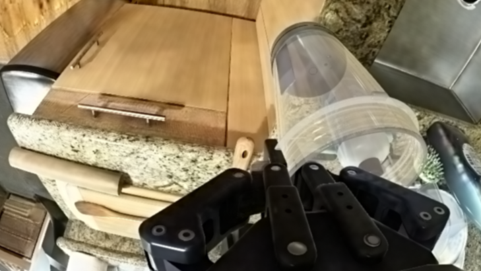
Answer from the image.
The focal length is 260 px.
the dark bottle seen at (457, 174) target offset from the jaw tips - 34.3 centimeters to the right, 11.1 centimeters down, 11.8 centimeters forward
